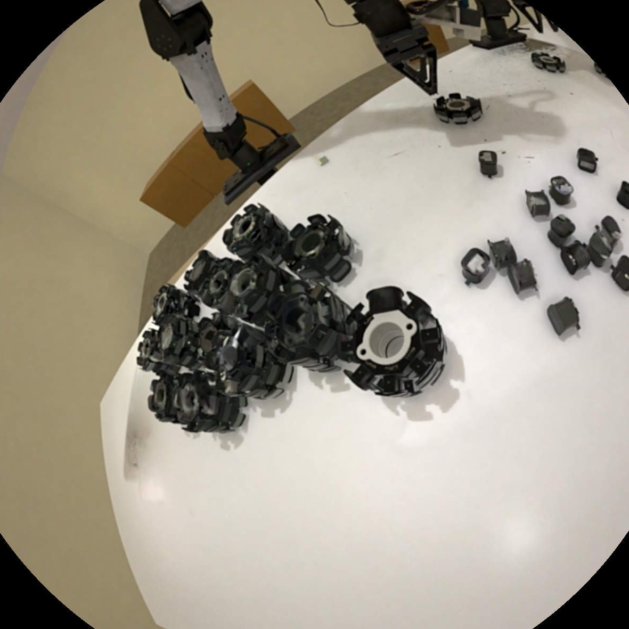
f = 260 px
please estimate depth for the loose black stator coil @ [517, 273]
18.8 cm
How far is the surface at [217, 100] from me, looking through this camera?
34.3 cm
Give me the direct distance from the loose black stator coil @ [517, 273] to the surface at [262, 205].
32.7 cm
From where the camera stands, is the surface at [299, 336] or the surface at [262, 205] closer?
the surface at [299, 336]
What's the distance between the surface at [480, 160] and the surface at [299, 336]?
30.6 cm
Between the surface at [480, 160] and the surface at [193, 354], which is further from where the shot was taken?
the surface at [193, 354]
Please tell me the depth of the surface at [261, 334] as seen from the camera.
29.4 cm
